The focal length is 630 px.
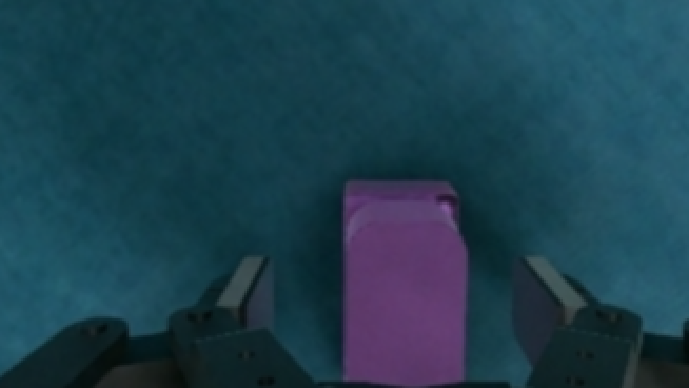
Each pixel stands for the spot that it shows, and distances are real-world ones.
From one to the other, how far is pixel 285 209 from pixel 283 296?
0.026 metres

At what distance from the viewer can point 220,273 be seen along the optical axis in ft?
0.625

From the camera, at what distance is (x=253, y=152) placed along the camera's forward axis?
183mm

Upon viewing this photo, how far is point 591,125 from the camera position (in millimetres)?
178

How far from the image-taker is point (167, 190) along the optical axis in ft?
0.610

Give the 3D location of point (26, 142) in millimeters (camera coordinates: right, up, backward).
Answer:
(-91, 15, -184)

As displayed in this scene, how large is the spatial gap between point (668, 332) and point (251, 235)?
4.98 inches

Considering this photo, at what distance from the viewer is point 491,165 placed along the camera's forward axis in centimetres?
18.2

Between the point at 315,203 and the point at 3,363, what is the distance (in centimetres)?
10.5

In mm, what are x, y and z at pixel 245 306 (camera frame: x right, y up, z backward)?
(-20, -23, -135)

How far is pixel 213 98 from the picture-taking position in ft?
0.589

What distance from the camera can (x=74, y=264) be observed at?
0.627 ft

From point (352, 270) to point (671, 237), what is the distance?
100 mm

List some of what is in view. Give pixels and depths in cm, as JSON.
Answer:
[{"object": "purple block", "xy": [416, 251], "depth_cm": 14.7}]

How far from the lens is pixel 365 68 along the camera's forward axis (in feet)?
0.580
